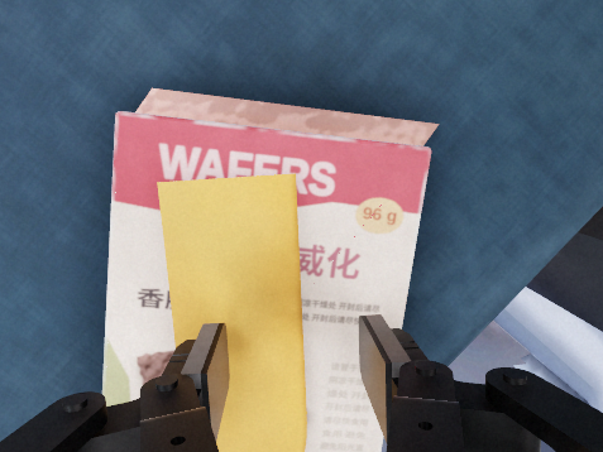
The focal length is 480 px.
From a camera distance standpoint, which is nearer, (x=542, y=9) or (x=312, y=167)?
(x=312, y=167)

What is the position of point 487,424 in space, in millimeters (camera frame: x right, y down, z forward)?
(40, 43, 105)

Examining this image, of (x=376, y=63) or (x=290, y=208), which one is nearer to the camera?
(x=290, y=208)

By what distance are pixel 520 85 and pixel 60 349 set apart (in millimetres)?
209

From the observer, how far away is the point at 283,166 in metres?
0.15

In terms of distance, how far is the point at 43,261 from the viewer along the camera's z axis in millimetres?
186

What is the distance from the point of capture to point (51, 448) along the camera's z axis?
89 millimetres

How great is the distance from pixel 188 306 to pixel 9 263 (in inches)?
3.17

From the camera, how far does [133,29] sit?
17.2cm

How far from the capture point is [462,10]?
0.587ft

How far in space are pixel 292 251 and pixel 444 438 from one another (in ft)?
0.29

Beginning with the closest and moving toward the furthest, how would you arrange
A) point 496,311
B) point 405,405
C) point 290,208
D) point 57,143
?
point 405,405, point 290,208, point 57,143, point 496,311

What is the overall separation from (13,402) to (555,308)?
58.5cm

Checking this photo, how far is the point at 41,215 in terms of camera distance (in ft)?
0.60

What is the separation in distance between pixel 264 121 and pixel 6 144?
9.9cm

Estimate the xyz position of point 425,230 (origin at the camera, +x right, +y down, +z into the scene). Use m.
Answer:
(0.050, 0.002, 0.194)

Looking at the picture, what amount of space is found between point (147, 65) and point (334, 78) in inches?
2.72

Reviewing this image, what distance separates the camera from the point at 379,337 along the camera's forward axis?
5.31 inches

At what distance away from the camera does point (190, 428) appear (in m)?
0.09

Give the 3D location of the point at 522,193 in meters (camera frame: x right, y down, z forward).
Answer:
(0.089, -0.013, 0.193)

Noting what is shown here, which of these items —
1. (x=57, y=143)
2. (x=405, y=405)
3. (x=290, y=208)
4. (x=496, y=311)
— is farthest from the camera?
(x=496, y=311)

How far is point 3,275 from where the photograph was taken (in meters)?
0.19

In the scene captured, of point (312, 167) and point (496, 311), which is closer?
point (312, 167)
